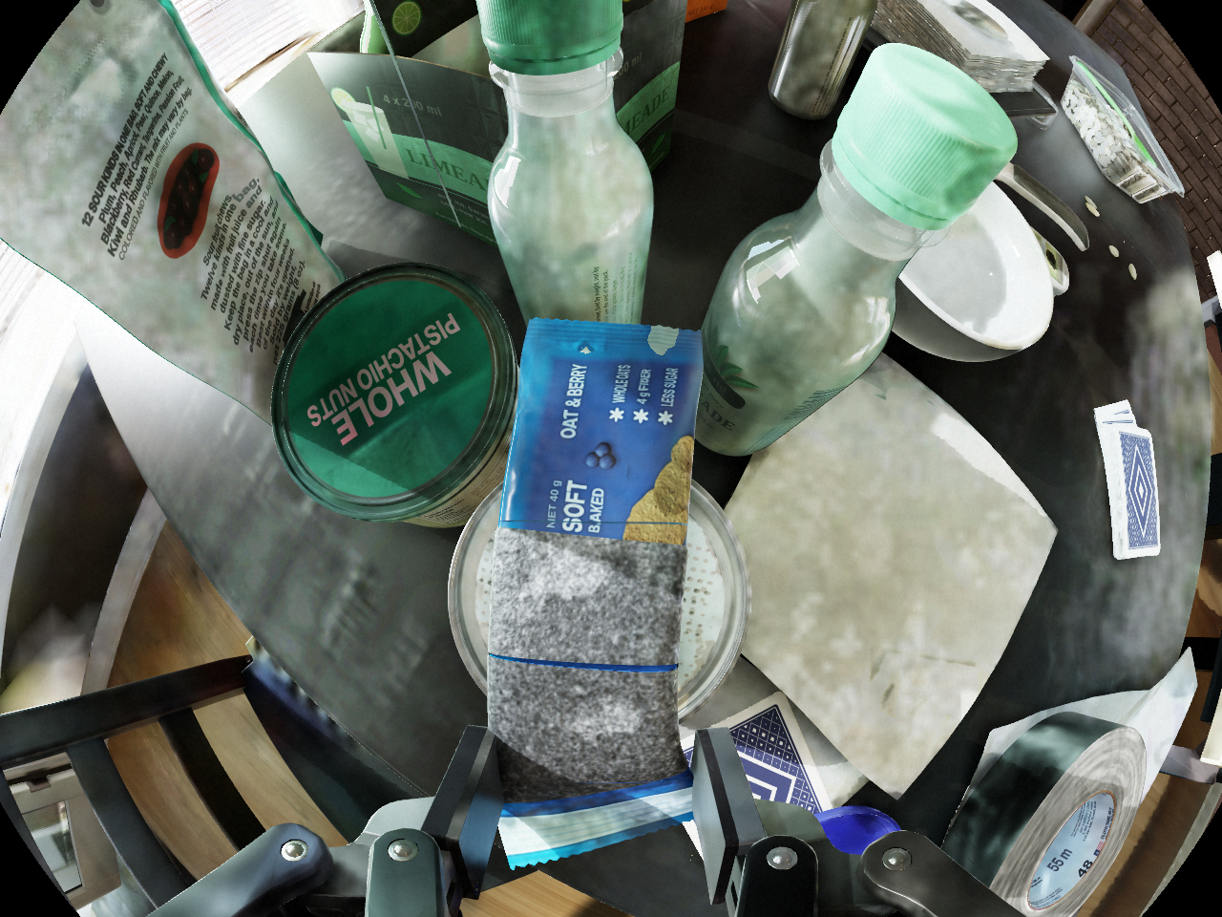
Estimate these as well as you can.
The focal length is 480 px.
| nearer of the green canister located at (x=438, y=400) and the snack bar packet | the snack bar packet |
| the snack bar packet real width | 1.6 inches |
